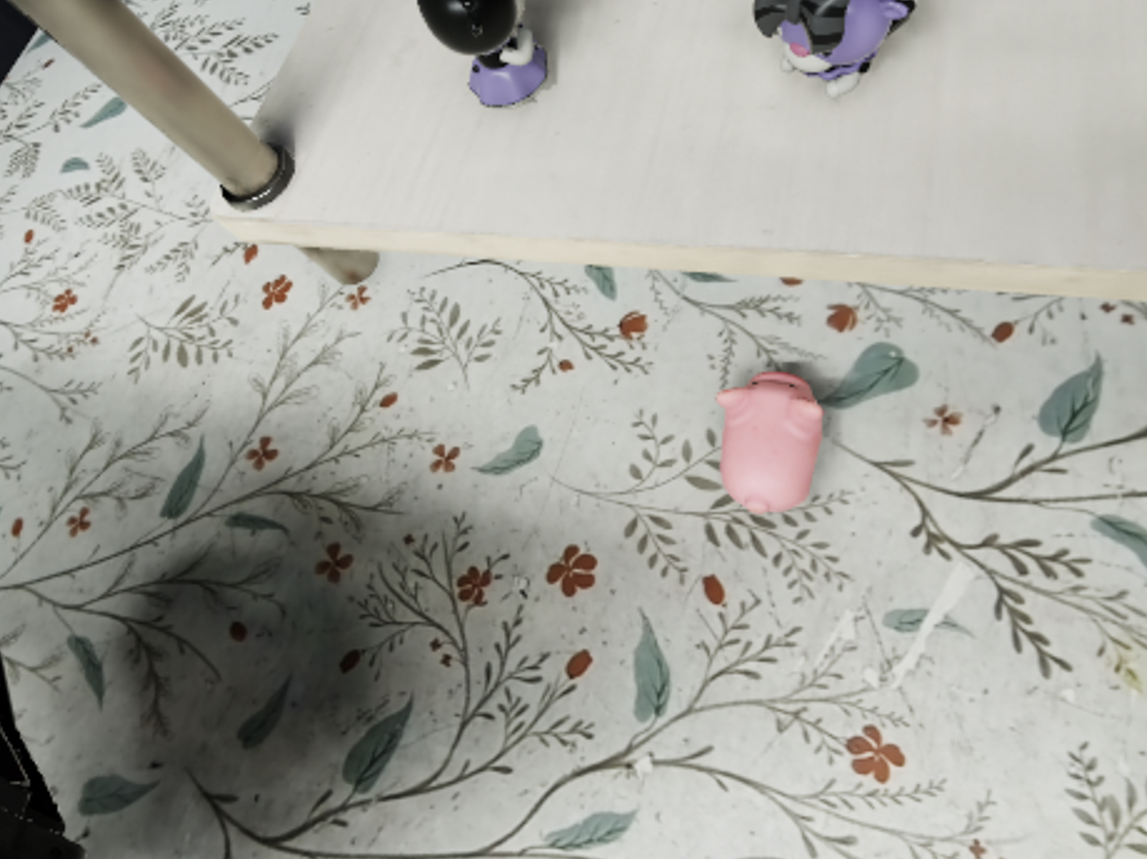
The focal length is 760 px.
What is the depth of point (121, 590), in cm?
30.1
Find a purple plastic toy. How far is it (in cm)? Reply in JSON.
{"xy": [813, 3], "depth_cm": 20.4}
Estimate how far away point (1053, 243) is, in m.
0.198
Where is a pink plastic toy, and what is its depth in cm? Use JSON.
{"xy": [783, 420], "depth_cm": 23.4}
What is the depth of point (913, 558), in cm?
23.3
